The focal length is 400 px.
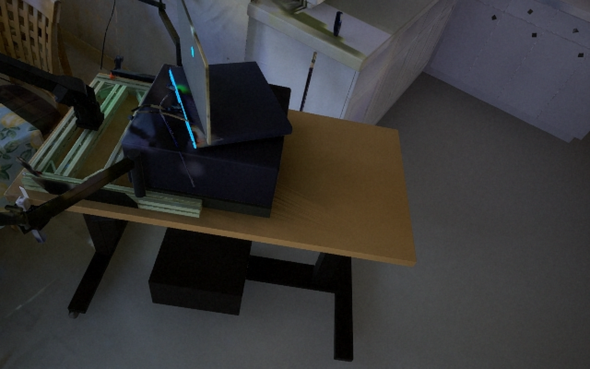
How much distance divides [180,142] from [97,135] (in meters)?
0.386

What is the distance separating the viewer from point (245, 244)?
1.694 m

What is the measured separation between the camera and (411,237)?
124.3 centimetres

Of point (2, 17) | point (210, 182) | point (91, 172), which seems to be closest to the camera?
point (210, 182)

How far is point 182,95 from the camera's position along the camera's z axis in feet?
3.662

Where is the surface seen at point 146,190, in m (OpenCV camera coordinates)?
(-0.422, 0.017, 1.137)

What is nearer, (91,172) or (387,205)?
(91,172)

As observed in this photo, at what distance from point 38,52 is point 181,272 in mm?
1101

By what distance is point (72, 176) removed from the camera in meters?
1.150

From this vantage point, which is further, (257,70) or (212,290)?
(212,290)

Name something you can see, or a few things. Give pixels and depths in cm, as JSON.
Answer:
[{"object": "open laptop", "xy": [237, 94], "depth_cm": 116.2}]

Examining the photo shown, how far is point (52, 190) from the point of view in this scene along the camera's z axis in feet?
3.599

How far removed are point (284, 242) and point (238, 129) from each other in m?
0.347

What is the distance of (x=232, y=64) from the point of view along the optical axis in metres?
1.258

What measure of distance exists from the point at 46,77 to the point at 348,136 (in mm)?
972

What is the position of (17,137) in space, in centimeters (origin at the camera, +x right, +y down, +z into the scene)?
(-88.9, -14.9, 128.4)

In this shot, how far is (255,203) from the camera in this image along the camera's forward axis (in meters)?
1.153

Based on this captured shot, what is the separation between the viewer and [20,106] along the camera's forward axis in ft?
5.790
